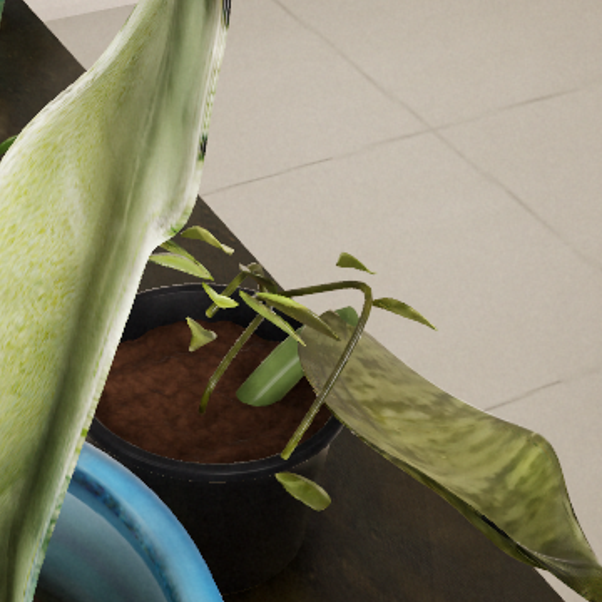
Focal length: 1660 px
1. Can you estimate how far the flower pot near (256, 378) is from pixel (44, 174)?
9.7 in.
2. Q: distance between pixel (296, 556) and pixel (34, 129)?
11.1 in.
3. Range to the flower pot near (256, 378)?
17.7 in.
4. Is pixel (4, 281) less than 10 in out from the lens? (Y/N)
Y.
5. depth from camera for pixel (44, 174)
8.1 in.
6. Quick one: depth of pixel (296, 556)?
18.5 in.
